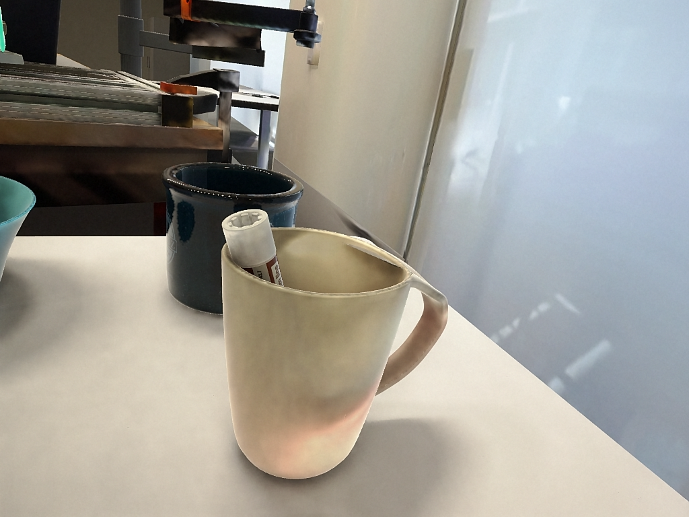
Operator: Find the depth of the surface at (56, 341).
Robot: about 0.287 meters
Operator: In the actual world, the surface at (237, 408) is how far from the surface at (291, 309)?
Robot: about 0.067 meters
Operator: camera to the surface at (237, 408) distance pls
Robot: about 0.207 meters
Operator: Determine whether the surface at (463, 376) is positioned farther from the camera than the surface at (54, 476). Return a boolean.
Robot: true
